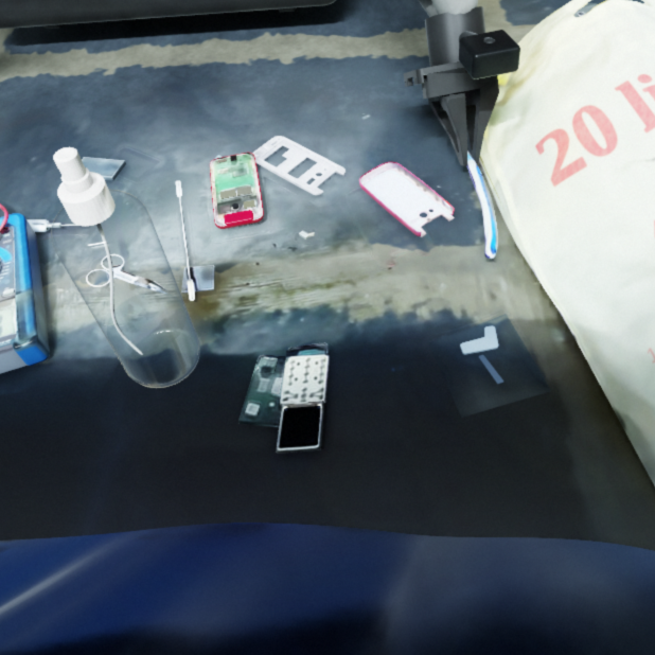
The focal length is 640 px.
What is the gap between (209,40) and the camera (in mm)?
885

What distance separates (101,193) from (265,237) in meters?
0.255

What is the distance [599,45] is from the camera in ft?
2.039

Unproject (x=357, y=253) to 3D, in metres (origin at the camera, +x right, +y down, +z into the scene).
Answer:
(0.030, -0.073, 0.635)

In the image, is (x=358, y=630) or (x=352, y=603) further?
(x=352, y=603)

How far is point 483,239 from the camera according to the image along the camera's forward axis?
63.5 centimetres

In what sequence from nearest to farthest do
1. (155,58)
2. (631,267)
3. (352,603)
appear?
1. (352,603)
2. (631,267)
3. (155,58)

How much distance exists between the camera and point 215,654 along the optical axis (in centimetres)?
30.5

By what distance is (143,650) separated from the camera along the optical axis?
0.328 m

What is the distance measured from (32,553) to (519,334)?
425 mm

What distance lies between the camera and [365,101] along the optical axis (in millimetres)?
779

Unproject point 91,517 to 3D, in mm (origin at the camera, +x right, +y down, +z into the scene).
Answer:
(-182, 147, 496)

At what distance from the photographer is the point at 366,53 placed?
2.753 ft

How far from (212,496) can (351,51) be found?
0.615 metres

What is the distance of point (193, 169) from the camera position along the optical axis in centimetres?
72.9

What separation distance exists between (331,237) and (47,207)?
32.2 centimetres

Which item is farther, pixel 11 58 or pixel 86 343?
pixel 11 58
